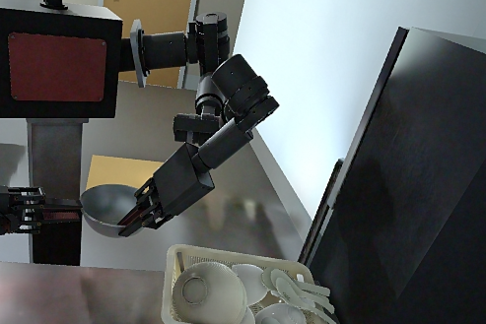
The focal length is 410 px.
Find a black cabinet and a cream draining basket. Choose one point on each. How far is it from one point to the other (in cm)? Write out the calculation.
Black cabinet: pixel (392, 61), depth ≈ 96.8 cm
Cream draining basket: pixel (168, 292), depth ≈ 93.5 cm
Offset in the image plane ≈ 75.1 cm
Depth offset = 96.8 - 93.5 = 3.3 cm
Total distance = √(offset in the image plane² + depth offset²) = √(75.1² + 3.3²) = 75.2 cm
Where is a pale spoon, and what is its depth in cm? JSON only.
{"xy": [294, 301], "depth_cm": 97.4}
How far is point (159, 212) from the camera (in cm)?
75.2
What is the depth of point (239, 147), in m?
0.670
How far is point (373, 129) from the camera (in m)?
1.024
